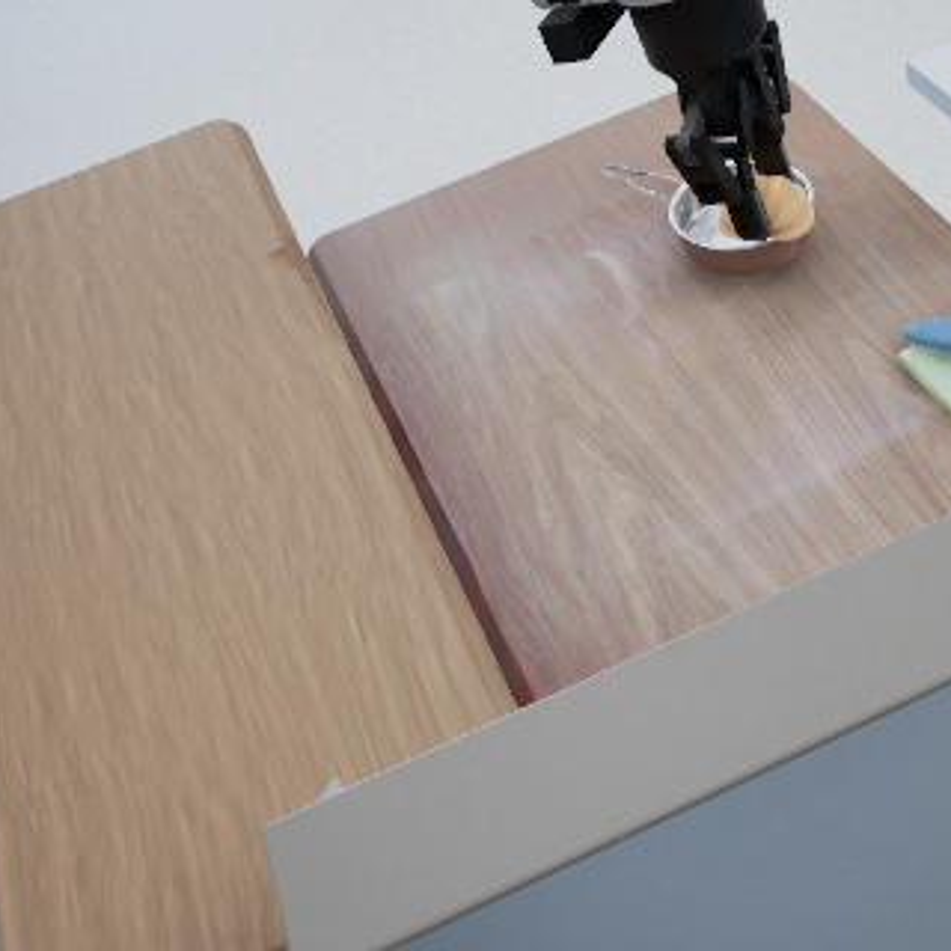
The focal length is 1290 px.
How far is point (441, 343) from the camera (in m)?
0.887
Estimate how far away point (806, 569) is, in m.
0.711
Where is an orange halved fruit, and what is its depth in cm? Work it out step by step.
Position in the image: (789, 212)
Edges: (778, 175), (796, 237)
Size in pixels = √((796 - 778)² + (237 - 175)²) = 65 px
True size ≈ 4.1 cm
Depth = focal length × true size / size in pixels = 1290 × 4.1 / 65 = 81.4 cm
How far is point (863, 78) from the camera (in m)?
2.128
